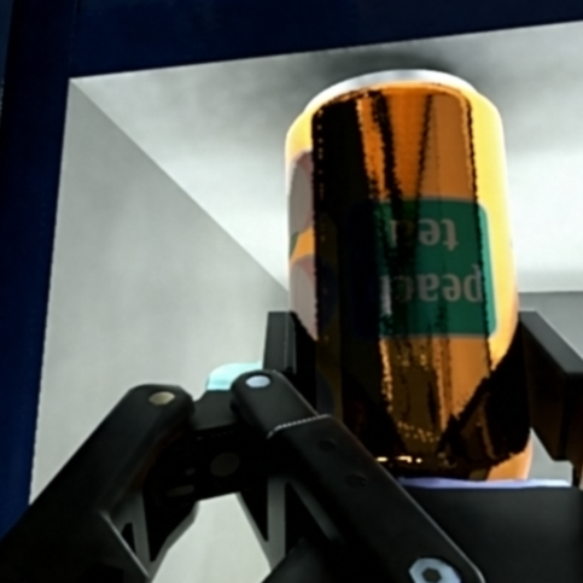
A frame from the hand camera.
Q1. Taking 75 cm as the threshold, is pixel x=532, y=249 beyond it from the camera?
A) No
B) Yes
A1. A) No

Q2. Please report the distance between the lens and pixel x=354, y=487.
A) 6 cm
B) 3 cm
C) 4 cm
D) 9 cm
A2. D) 9 cm

Q3. distance pixel x=354, y=487 and pixel x=180, y=126
A) 3 cm
B) 15 cm
C) 7 cm
D) 1 cm
A3. B) 15 cm

Q4. Less than 10 cm from the camera: is that where pixel x=13, y=380 is?
A) No
B) Yes
A4. A) No

Q5. Let me know the depth of pixel x=423, y=191.
A) 30 cm
B) 14 cm
A5. B) 14 cm

